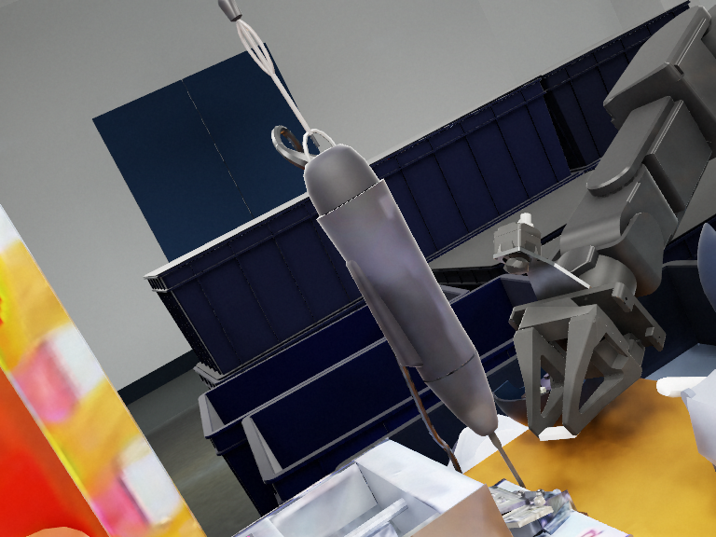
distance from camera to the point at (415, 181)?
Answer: About 2.45 meters
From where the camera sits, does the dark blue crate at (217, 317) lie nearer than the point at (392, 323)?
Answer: No
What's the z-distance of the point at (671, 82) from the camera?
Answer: About 0.77 meters
